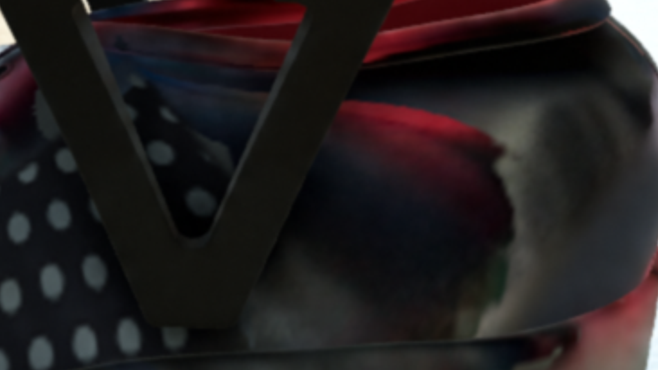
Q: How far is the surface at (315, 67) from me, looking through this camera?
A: 0.439 metres
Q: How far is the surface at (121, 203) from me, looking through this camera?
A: 0.454 metres
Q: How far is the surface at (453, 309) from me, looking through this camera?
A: 0.469 metres
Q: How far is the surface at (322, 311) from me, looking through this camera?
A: 0.468 metres
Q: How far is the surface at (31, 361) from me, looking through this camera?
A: 0.467 metres
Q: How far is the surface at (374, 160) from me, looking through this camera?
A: 0.472 metres
